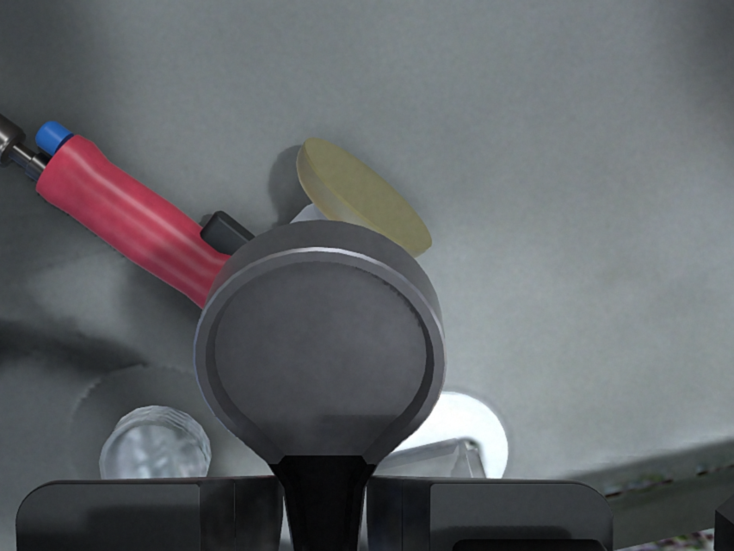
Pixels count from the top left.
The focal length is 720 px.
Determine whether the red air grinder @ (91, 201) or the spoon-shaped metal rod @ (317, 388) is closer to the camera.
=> spoon-shaped metal rod
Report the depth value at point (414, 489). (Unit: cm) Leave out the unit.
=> 12.3
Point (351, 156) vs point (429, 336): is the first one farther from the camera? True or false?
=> true
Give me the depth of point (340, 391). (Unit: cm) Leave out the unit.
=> 16.1
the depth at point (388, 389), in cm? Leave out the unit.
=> 16.0
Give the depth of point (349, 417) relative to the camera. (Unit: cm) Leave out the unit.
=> 16.3
